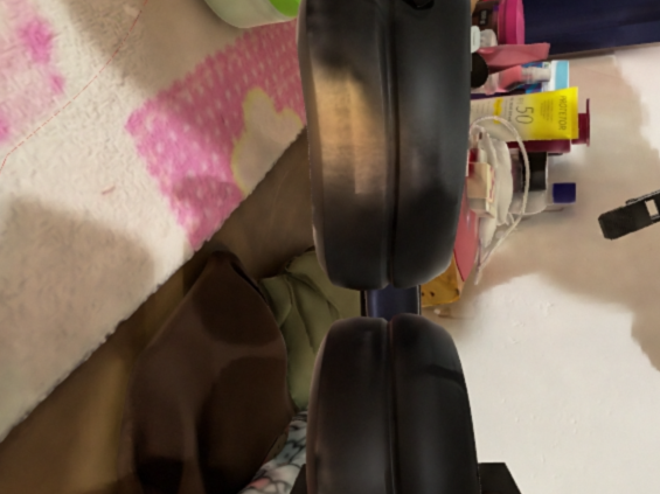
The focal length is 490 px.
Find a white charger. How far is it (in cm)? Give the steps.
Position in the image: (479, 201)
Opposite edges: (481, 131), (481, 217)
Size in pixels = 217 - 131 = 86 px
Real size ≈ 9.4 cm
Depth = focal length · real size / size in pixels = 490 · 9.4 / 86 = 53.6 cm
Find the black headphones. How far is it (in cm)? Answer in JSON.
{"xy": [363, 46], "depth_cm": 8.3}
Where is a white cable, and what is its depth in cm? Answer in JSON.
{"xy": [527, 173], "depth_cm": 56.4}
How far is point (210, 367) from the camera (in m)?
0.217
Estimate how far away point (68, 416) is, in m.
0.184
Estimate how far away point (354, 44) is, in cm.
8.3
